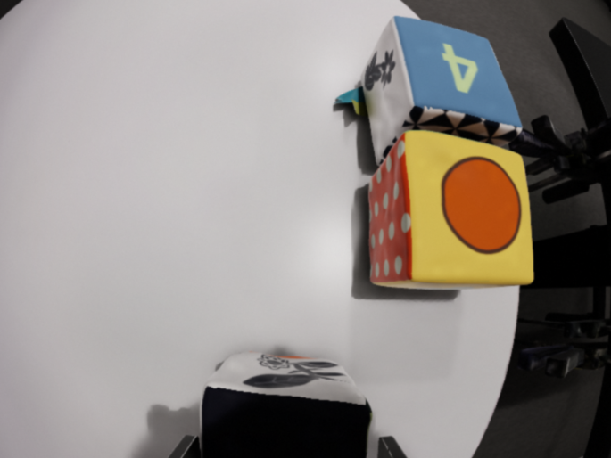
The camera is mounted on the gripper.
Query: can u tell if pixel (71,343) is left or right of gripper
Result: left
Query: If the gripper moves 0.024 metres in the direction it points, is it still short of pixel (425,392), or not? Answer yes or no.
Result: yes
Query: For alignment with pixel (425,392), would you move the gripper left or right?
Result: right
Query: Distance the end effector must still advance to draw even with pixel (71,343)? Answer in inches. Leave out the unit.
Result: 2.2
